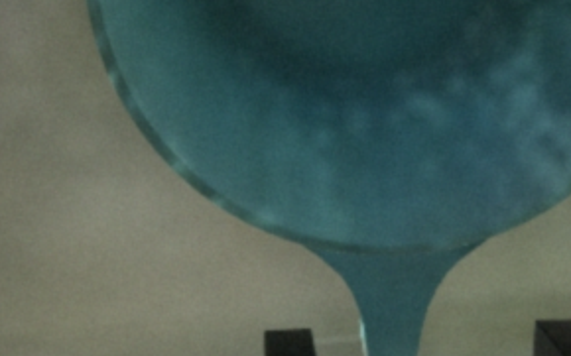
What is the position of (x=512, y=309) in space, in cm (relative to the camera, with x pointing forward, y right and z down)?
(25.7, 5.5, 3.2)

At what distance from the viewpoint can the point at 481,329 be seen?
25.7 cm

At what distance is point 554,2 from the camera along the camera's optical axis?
21.6cm

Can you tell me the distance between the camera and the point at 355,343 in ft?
0.840

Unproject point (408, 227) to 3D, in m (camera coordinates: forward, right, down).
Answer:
(0.190, 0.022, 0.009)

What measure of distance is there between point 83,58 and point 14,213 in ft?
0.130

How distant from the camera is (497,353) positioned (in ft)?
0.840

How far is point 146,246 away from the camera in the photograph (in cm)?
24.9

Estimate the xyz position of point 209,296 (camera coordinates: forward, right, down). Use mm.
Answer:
(253, -18, 28)

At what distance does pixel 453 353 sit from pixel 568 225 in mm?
41

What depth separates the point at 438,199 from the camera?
19.7 centimetres

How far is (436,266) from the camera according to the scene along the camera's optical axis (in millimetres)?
186

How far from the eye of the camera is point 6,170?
24.2 centimetres

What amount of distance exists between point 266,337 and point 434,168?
62 millimetres

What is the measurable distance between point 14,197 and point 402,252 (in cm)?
10.1

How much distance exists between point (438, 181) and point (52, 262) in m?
0.096

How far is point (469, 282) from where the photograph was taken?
25.5 cm

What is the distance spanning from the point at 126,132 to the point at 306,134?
0.147 ft
